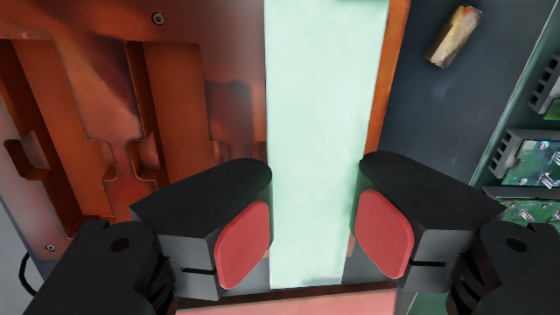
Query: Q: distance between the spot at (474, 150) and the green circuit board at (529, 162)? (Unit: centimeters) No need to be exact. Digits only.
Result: 4
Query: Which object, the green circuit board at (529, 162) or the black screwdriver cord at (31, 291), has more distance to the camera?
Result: black screwdriver cord
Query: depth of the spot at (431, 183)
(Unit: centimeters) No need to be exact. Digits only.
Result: 14
